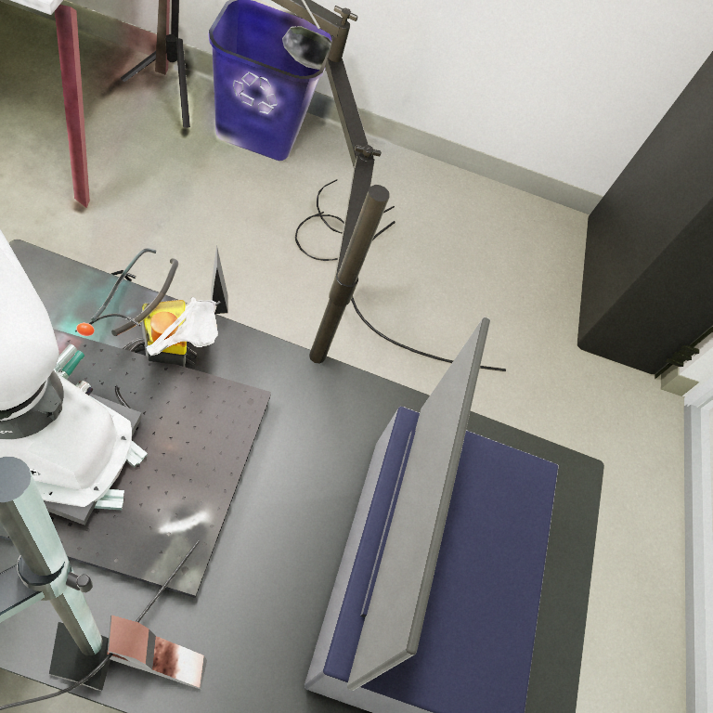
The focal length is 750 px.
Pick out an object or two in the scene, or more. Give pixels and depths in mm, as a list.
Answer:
- laptop (438, 577): 965 mm

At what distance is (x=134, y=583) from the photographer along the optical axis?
1.00m

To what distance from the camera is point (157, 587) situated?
1.01 metres

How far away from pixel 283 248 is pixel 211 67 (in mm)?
783

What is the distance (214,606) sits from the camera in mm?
1014

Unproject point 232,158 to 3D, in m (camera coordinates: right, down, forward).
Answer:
(-0.413, -0.661, 2.508)

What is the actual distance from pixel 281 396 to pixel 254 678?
1.370 ft

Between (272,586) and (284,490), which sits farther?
(284,490)

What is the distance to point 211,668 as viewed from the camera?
97.5cm

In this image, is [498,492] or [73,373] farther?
[73,373]

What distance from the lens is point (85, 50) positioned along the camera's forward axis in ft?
8.53

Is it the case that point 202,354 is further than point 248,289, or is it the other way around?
point 248,289

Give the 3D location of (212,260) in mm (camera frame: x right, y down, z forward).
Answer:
(-437, -291, 2279)

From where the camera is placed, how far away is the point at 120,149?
241.5 centimetres

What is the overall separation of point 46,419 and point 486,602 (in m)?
0.60

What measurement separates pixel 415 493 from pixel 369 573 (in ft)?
0.45

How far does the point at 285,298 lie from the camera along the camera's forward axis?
7.451 ft

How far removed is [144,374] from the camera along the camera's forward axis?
113.9cm
